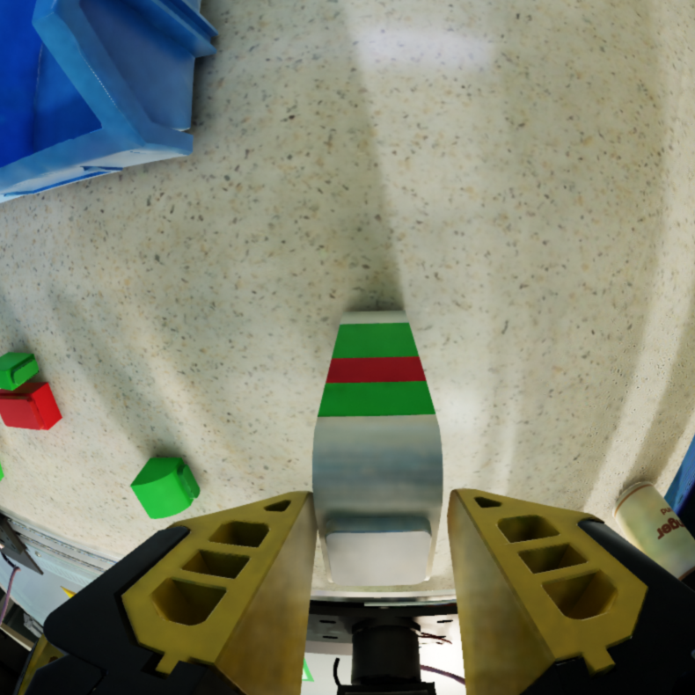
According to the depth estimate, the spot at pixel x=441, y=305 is 18 cm from the camera.
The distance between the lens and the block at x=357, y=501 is 8 cm.
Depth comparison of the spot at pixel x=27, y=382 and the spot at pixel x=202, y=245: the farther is the spot at pixel x=27, y=382.
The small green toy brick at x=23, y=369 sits 20 cm from the camera.
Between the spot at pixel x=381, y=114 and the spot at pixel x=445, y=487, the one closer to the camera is the spot at pixel x=381, y=114.
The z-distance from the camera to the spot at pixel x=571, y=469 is 22 cm.
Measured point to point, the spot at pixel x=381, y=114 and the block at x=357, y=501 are 16 cm apart.
